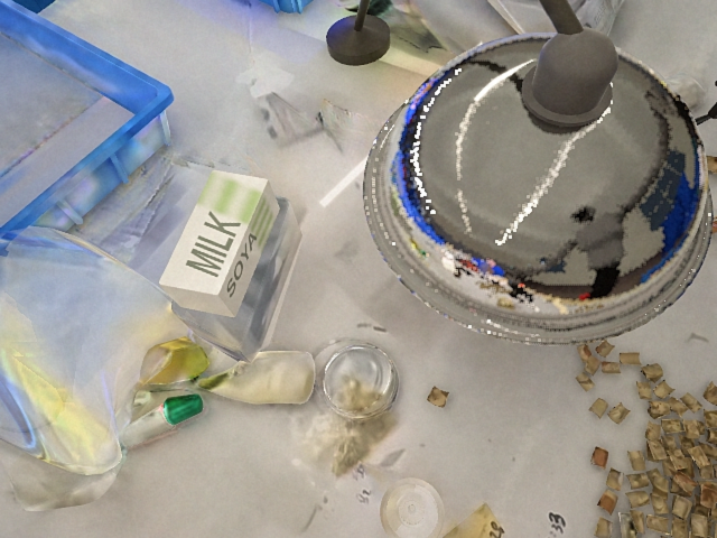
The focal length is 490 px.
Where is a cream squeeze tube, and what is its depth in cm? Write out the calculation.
Pixel: (295, 383)
Opposite edges: (207, 377), (314, 377)
Apparent size = 314 - 207 = 107 px
True size ≈ 10.3 cm
Depth = focal length · true size / apparent size = 490 · 10.3 / 107 = 47.2 cm
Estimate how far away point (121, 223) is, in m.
0.586
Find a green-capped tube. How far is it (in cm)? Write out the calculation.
Pixel: (137, 435)
Opposite edges: (123, 443), (165, 418)
Apparent size = √((165 - 123)² + (443 - 418)²) = 49 px
True size ≈ 4.3 cm
Depth = focal length · true size / apparent size = 490 · 4.3 / 49 = 43.0 cm
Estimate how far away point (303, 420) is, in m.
0.453
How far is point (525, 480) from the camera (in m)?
0.412
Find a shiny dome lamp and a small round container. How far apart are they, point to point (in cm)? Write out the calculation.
Shiny dome lamp: pixel (592, 248), depth ≈ 28.2 cm
Small round container: pixel (356, 396), depth ≈ 45.7 cm
Gap in the image plane ≈ 18.7 cm
Depth gap = 45.7 - 28.2 = 17.5 cm
Total distance = √(gap in the image plane² + depth gap²) = √(18.7² + 17.5²) = 25.6 cm
